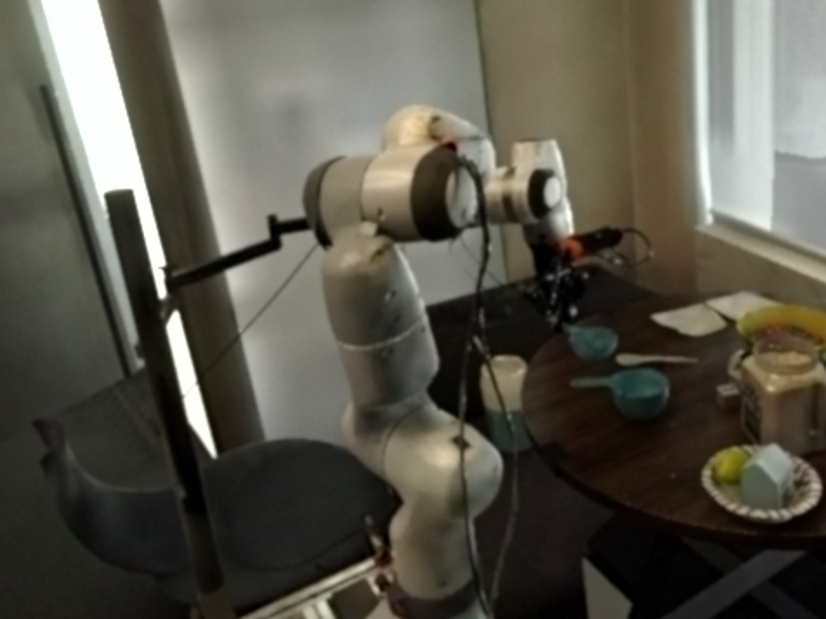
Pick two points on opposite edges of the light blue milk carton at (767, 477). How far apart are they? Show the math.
Real size ≈ 6.7 cm
Endpoints: (740, 477), (792, 477)
Size in the image = 792 - 740 = 52 px
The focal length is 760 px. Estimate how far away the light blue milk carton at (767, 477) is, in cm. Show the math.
Depth = focal length * real size / size in the image = 760 * 6.7 / 52 = 97.9 cm
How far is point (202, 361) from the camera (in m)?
2.486
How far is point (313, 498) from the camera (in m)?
2.136
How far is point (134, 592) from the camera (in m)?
2.495
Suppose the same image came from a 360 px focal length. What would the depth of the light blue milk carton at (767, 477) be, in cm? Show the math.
Depth = focal length * real size / size in the image = 360 * 6.7 / 52 = 46.4 cm
